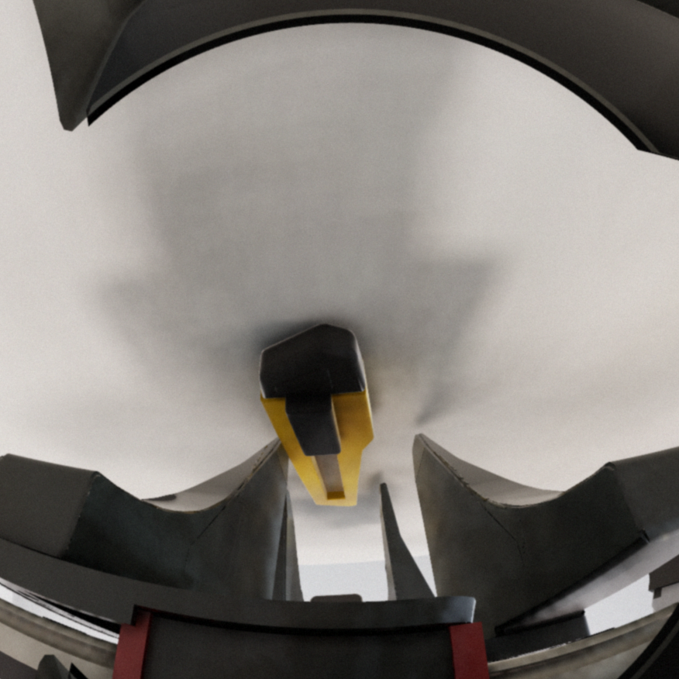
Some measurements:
Along the camera's viewing axis, pixel <403, 452> is 17.9 cm out.
From the viewpoint of this photo, the yellow utility knife near <319, 447> is 12.3 cm away.
The nearer to the camera, of pixel <434, 400> and pixel <454, 584>, is pixel <454, 584>.
Relative to the camera, pixel <340, 263> sits at a depth of 8.6 cm.
